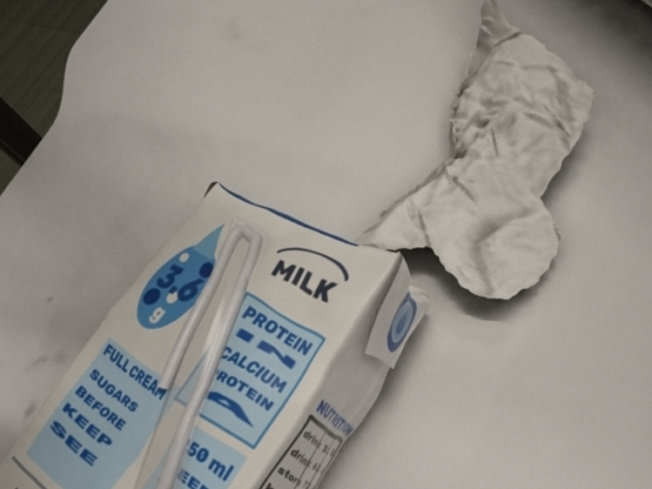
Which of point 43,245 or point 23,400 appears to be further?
point 43,245

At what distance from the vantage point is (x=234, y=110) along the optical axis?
0.257 meters

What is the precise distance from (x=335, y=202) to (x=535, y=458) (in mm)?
109

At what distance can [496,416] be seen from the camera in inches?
6.53

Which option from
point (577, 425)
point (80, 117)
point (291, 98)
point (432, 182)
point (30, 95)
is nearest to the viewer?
point (577, 425)

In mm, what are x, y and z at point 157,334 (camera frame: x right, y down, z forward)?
(-43, 23, 152)

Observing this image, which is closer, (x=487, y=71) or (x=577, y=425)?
(x=577, y=425)

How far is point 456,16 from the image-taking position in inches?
9.92

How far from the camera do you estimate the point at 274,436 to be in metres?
0.132

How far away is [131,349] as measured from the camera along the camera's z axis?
0.153 metres

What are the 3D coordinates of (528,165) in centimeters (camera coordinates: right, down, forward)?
(6.4, -2.5, 18.8)

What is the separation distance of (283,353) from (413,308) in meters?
0.041

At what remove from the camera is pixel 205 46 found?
0.931 feet

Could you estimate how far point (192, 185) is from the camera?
0.241 metres

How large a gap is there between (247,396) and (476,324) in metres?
0.079

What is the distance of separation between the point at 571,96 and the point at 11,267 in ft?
0.718

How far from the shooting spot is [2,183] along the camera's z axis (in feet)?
4.693

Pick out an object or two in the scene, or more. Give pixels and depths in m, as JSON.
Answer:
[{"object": "crumpled white paper", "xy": [495, 212], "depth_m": 0.184}]
